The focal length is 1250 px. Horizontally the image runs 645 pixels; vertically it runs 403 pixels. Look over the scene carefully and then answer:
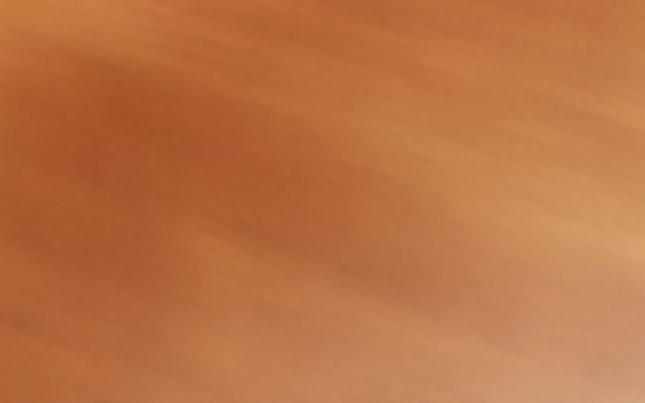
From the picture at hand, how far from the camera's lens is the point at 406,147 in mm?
204

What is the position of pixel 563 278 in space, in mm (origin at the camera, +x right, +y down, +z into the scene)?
(38, 12, 199)

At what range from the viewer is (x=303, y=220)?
0.201m

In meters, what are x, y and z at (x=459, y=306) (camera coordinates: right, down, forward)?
(0.022, 0.016, 0.198)

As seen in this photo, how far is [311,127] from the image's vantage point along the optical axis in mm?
204

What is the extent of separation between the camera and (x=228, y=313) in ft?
0.649

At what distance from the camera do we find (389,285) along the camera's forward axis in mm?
199

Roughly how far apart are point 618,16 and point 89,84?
89 millimetres

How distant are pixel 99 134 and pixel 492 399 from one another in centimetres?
7.5

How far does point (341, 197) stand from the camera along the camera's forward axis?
202 mm

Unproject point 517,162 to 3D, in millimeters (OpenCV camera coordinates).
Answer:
(32, -6, 203)

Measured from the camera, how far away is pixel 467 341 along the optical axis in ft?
0.647

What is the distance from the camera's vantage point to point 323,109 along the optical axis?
0.205 meters

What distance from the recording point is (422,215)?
20.1cm
